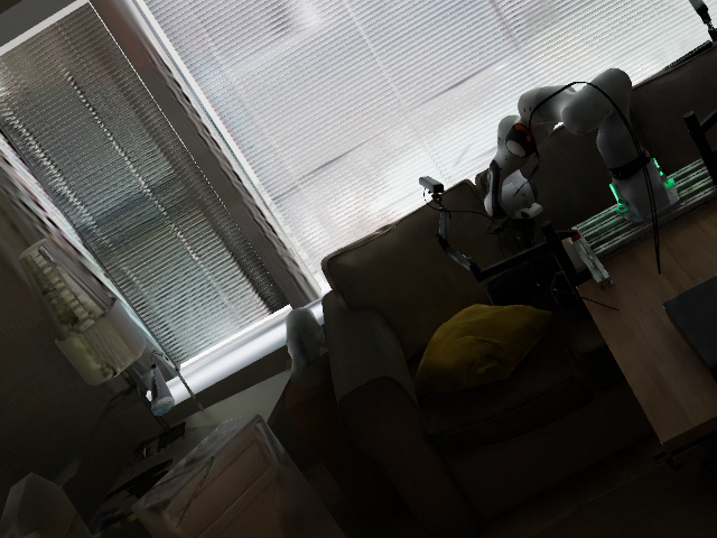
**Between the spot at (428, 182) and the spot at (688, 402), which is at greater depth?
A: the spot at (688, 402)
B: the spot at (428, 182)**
B

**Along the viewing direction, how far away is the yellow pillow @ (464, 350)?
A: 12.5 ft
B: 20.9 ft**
A

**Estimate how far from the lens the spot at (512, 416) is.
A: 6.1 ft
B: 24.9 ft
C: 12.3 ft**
C

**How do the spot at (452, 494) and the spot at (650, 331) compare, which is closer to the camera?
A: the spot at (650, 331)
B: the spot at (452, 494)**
A

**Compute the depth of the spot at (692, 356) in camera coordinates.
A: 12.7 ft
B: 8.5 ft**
B

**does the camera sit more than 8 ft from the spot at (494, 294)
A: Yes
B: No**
A

